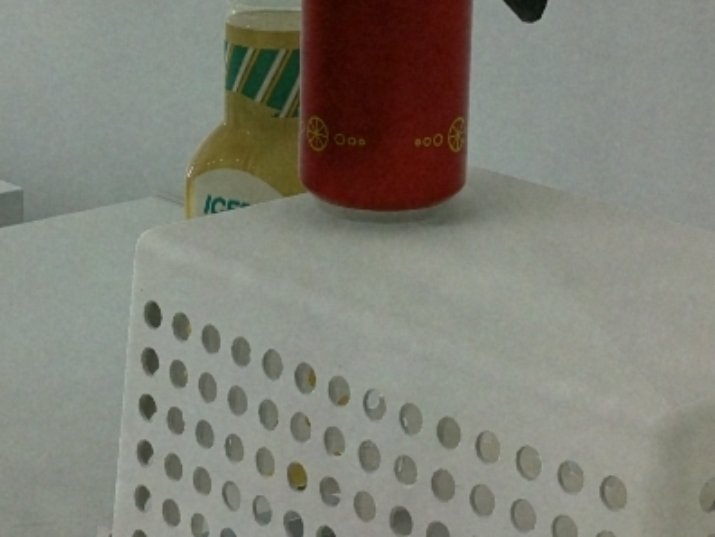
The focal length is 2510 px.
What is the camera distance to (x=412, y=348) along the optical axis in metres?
0.733

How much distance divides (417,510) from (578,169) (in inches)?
17.07

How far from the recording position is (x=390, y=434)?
742 millimetres

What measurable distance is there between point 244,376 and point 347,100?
0.101 m

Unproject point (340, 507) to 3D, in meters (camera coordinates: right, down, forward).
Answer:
(-0.005, 0.072, 0.762)

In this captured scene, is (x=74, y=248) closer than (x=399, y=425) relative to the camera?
No

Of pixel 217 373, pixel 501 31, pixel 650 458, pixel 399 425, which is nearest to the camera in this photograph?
pixel 650 458

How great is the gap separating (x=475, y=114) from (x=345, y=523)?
460mm

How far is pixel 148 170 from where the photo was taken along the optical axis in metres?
1.397

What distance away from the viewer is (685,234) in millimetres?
835

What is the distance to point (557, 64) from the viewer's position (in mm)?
1145

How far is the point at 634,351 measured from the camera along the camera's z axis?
721 mm

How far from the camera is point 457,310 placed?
75.3cm

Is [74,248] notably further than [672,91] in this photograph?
Yes

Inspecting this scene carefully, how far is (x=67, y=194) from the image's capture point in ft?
4.794

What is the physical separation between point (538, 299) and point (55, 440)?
1.091 ft

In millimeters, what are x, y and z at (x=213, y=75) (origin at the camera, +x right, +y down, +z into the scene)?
(-77, -103, 1337)

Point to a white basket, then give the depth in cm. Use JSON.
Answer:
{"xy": [517, 358], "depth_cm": 71.2}
